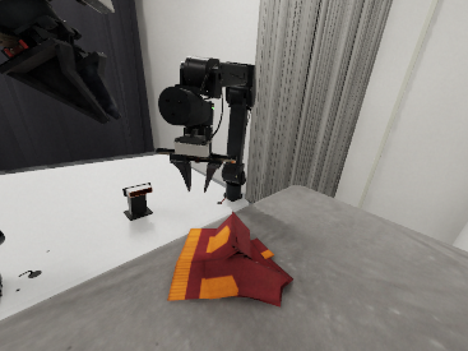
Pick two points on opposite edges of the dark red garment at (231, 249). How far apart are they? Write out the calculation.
Actual span ≈ 21.4 cm
Endpoints: (229, 295), (234, 212)
Apparent span = √((234 − 229)² + (295 − 212)²) = 83 px
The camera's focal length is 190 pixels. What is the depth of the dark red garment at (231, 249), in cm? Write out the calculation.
Distance from the camera = focal length × actual span ÷ apparent span = 190 × 21.4 ÷ 83 = 49.0 cm
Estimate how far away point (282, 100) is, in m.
1.637
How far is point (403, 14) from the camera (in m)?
1.058
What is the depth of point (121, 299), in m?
0.376
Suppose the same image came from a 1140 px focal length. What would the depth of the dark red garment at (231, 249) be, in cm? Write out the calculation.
Distance from the camera = focal length × actual span ÷ apparent span = 1140 × 21.4 ÷ 83 = 293.9 cm
